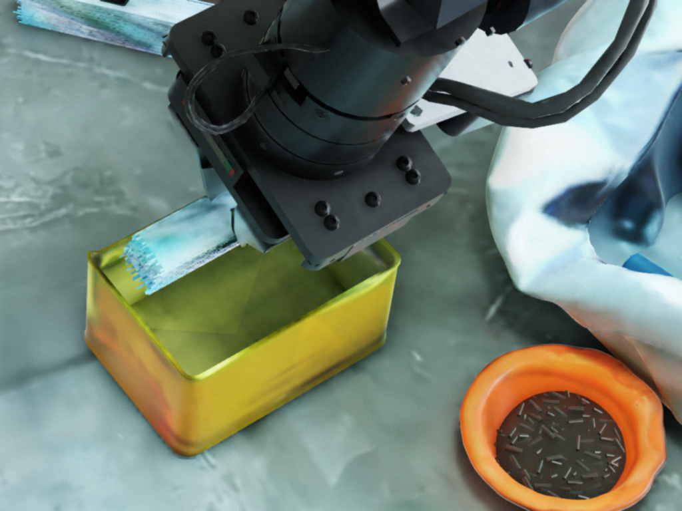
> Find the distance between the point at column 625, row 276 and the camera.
907mm
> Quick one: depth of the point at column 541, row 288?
934mm
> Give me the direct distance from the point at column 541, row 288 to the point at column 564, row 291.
13mm
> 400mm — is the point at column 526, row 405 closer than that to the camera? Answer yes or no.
no
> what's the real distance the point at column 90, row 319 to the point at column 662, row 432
243mm
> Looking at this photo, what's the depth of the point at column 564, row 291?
925mm
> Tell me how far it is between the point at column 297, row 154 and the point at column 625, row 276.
182mm
